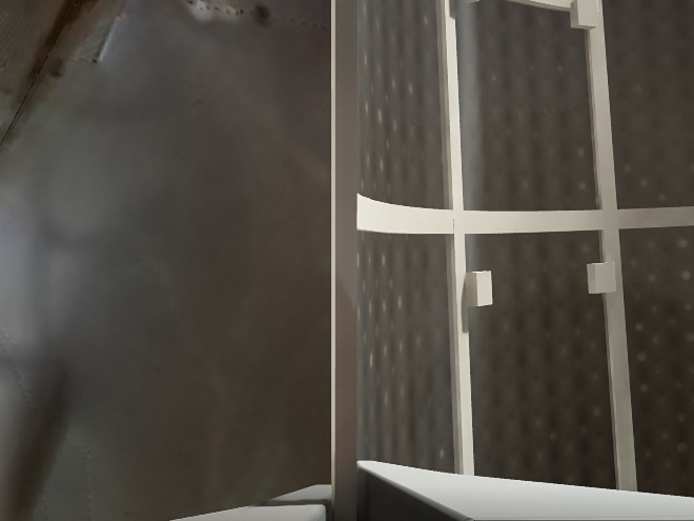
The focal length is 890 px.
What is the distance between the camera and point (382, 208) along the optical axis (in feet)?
0.475

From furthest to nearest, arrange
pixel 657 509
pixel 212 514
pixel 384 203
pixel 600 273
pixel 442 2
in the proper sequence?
1. pixel 600 273
2. pixel 442 2
3. pixel 384 203
4. pixel 212 514
5. pixel 657 509

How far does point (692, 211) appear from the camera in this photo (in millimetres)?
225

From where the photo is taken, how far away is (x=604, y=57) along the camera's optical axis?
0.219m

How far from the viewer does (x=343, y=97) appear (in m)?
0.080

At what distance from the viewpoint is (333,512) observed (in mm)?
83

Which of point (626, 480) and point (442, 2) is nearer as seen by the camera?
point (442, 2)

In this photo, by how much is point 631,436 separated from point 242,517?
170mm

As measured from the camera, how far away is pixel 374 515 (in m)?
0.074

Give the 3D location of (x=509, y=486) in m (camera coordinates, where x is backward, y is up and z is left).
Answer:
(-0.058, -0.015, -0.011)

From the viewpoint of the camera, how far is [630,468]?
21.6 centimetres

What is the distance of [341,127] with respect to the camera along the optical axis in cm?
8.0

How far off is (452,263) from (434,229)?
0.037 ft

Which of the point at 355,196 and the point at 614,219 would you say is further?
the point at 614,219

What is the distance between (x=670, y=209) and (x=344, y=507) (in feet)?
0.550

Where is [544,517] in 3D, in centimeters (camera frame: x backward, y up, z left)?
(-3.8, -1.1, -0.8)

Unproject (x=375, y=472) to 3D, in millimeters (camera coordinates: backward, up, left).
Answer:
(-78, -19, -3)

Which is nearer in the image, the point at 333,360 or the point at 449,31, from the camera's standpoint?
the point at 333,360

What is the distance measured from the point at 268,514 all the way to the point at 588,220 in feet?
0.529

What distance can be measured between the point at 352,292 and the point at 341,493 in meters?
0.018

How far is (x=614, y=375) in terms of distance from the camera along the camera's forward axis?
8.50 inches

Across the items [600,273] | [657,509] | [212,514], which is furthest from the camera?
[600,273]

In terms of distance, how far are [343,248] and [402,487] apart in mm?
28
